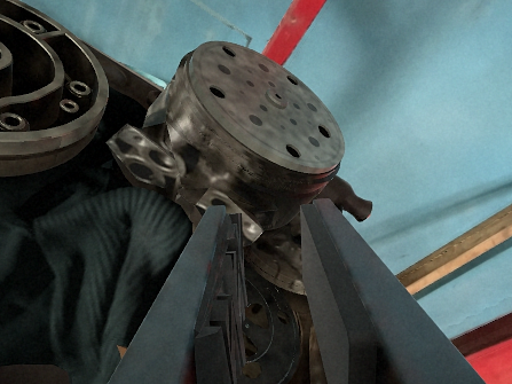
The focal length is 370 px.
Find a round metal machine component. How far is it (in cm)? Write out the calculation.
Pixel: (254, 96)
Edges: (193, 53), (338, 162)
Apparent span = √((338 − 193)² + (162 − 53)²) = 181 px
Physical span ≈ 10.9 cm
Depth = focal length × physical span ÷ apparent span = 370 × 10.9 ÷ 181 = 22.3 cm
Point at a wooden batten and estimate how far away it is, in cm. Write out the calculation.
Pixel: (420, 275)
Edges: (475, 225), (490, 249)
Apparent span = √((490 − 475)² + (249 − 225)²) = 28 px
Physical span ≈ 6.6 cm
Depth = focal length × physical span ÷ apparent span = 370 × 6.6 ÷ 28 = 87.2 cm
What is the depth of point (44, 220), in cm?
18.6
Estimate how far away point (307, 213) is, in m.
0.08
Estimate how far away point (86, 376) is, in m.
0.22
